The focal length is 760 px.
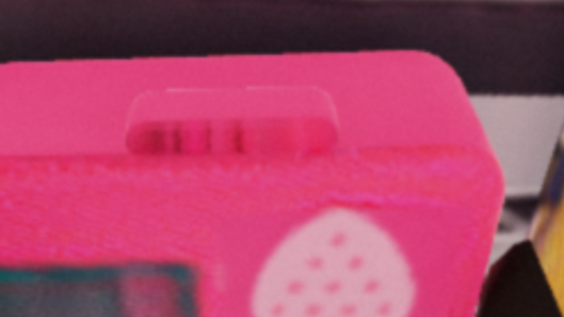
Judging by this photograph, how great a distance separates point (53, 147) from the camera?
4.10 inches

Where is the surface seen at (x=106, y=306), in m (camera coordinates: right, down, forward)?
(-0.028, 0.023, 0.118)

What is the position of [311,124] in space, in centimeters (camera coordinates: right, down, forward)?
(0.4, -0.5, 10.4)

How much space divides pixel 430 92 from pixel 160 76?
41 millimetres

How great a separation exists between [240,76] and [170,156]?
2.2cm

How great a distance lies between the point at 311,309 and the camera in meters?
0.12

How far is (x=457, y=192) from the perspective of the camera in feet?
0.35

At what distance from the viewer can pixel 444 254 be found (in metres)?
0.12

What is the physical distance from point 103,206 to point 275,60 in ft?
0.12

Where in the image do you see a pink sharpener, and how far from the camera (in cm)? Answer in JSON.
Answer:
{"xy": [181, 217], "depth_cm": 10.8}

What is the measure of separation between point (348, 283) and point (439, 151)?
0.03 meters

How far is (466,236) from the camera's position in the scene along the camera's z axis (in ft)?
0.37

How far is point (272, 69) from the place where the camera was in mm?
122

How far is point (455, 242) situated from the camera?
114mm

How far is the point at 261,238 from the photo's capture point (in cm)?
11.1
